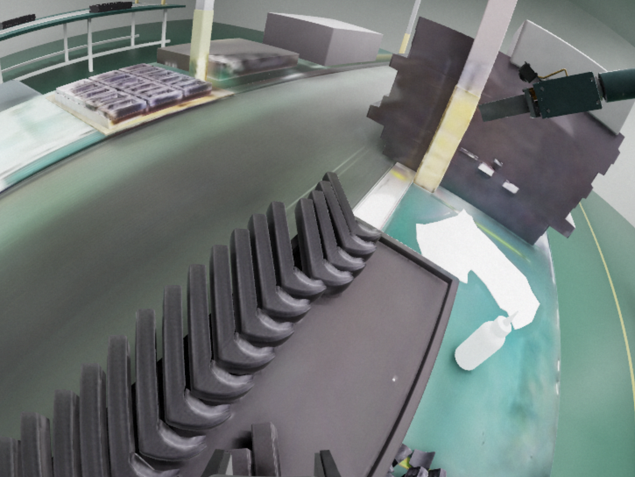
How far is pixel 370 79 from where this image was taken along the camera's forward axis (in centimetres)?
144.2

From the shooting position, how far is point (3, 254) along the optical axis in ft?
0.98

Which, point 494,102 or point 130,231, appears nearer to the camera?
point 494,102

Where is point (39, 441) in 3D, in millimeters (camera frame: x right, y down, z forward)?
(-149, 113, 104)

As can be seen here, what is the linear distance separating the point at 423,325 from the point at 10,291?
481 millimetres

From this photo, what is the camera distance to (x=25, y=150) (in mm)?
461

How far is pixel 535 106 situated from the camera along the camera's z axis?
1.025 feet

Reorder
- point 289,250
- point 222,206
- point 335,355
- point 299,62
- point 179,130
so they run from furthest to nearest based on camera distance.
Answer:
point 299,62
point 179,130
point 222,206
point 289,250
point 335,355

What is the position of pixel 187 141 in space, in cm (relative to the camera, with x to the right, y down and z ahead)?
(-26.4, -20.3, 61.0)

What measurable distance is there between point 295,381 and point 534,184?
676 mm

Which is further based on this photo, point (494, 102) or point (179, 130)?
point (179, 130)

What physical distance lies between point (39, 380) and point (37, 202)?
31.8 centimetres

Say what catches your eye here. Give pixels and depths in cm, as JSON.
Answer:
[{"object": "hooked bar", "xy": [209, 416], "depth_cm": 15.5}, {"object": "flat white sheet", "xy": [460, 249], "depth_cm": 54.9}, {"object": "post", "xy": [461, 96], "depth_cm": 55.3}]

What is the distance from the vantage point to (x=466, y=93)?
545 millimetres

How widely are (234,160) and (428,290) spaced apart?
43.9cm

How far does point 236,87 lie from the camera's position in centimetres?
89.7

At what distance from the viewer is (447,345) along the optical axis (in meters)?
0.40

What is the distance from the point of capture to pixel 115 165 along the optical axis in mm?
500
